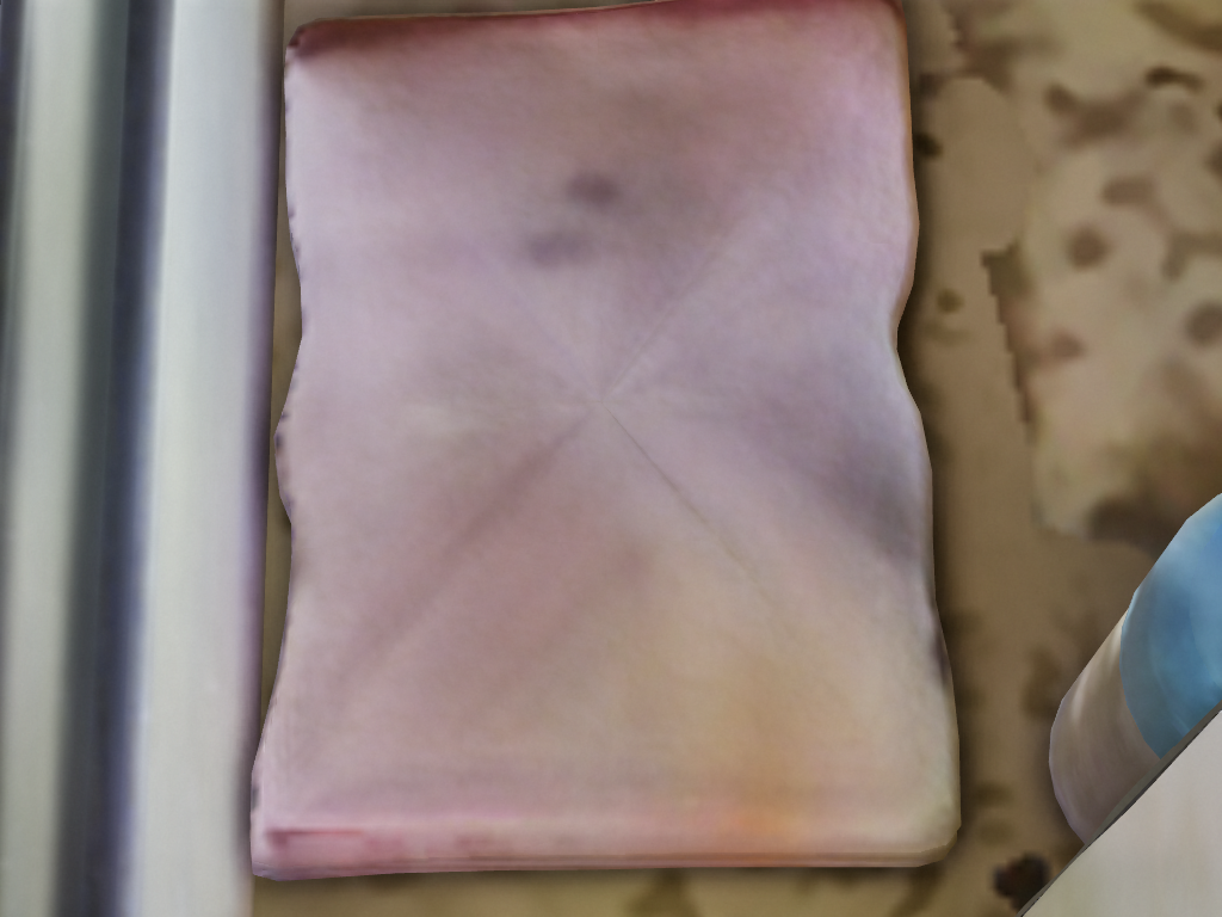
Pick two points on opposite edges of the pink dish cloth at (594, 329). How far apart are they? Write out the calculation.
Physical size ≈ 10.9 cm
Edge pixels: (587, 7), (606, 869)
Apparent size = √((606 − 587)² + (869 − 7)²) = 862 px
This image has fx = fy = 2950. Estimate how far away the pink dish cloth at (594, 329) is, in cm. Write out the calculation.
Depth = focal length × physical size ÷ apparent size = 2950 × 10.9 ÷ 862 = 37.3 cm
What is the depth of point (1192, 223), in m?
0.381
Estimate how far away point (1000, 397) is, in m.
0.373
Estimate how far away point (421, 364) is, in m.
0.361
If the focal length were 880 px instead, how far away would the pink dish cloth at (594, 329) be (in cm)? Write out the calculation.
Depth = focal length × physical size ÷ apparent size = 880 × 10.9 ÷ 862 = 11.1 cm
